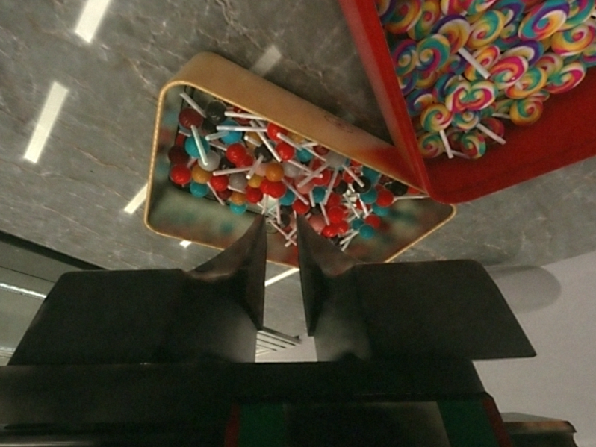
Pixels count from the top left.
Compared with the spot at pixel (72, 113), the spot at pixel (7, 319) is farther from the lens by 245 mm.
Relative to the spot at pixel (347, 86), the spot at pixel (14, 313) is further back by 227 mm.
From the camera's viewpoint, the closer of the spot at pixel (36, 274) and the spot at pixel (92, 428) is the spot at pixel (92, 428).
The distance of the spot at pixel (92, 428) from the spot at pixel (347, 86) is about 172 mm.
The estimated distance from the spot at pixel (36, 274) to the spot at pixel (72, 113) is 279 mm.
The range from the camera to the spot at pixel (460, 351) is 32 mm.
